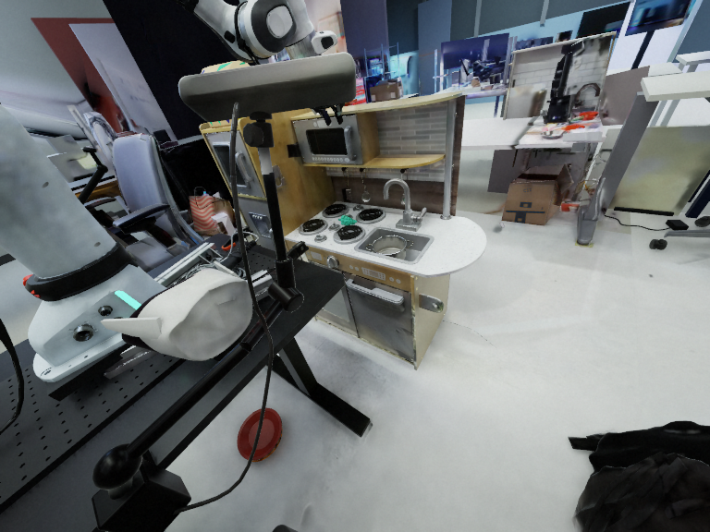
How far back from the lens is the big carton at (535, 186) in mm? The depth is 1688mm.
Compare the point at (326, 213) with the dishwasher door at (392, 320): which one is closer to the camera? Pretty sure it's the dishwasher door at (392, 320).
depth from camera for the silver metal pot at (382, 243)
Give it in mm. Approximately 992mm.
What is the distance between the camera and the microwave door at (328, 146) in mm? The microwave door at (328, 146) sits about 976mm away.
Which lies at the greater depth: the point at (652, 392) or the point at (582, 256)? The farther one is the point at (582, 256).
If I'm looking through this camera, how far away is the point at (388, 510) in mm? The camera is 778mm from the point at (388, 510).
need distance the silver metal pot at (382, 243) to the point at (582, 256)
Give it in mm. My estimate is 1361mm.
